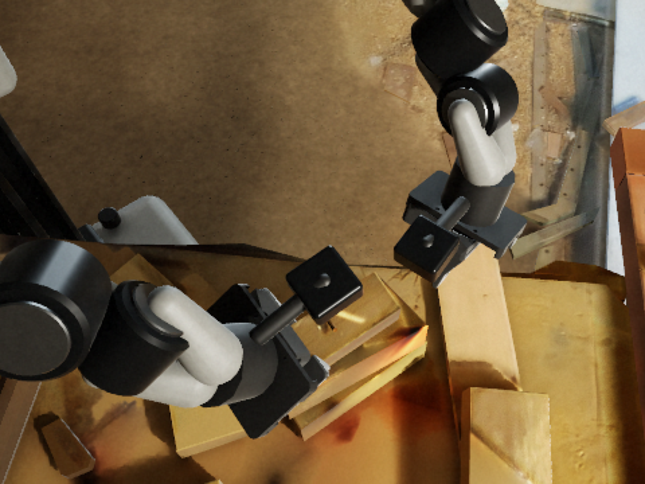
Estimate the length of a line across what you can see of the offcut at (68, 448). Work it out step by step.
True size ≈ 6.0 cm
Edge pixels: (54, 420), (81, 474)
Size in pixels = √((81 - 54)² + (474 - 420)²) = 60 px
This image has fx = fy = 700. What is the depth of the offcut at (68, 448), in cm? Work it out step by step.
Distance = focal length · true size / size in pixels = 700 · 6.0 / 60 = 70.0 cm
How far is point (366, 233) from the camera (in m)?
1.733
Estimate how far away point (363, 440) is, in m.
0.701
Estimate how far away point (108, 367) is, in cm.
41.4
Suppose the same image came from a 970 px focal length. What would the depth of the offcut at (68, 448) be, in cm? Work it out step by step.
Distance = focal length · true size / size in pixels = 970 · 6.0 / 60 = 97.0 cm
